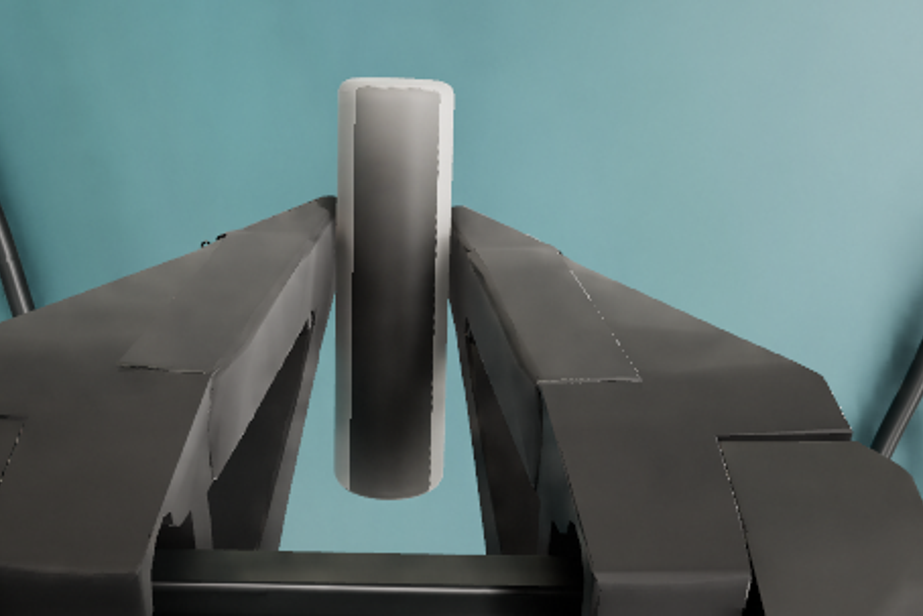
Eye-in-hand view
Q: What depth would a depth sensor at the camera report for the rounded bar, in mm?
A: ~149 mm
Q: Can you estimate how wide the rounded bar actually is, in mm?
A: ~16 mm
Q: Quick question, how long is the rounded bar, in mm?
A: ~59 mm
